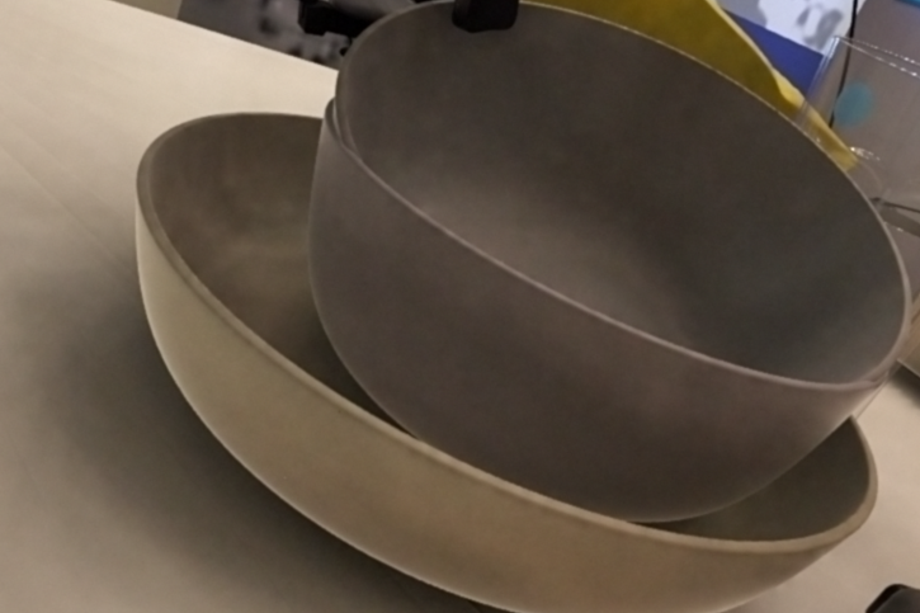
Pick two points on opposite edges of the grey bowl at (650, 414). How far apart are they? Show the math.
Real span ≈ 12.9 cm
Edges: (308, 234), (785, 472)
Span in pixels = sqrt((785 - 308)^2 + (472 - 234)^2) = 533 px
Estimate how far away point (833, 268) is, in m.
0.264
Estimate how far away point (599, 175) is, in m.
0.322
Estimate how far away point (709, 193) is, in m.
0.307
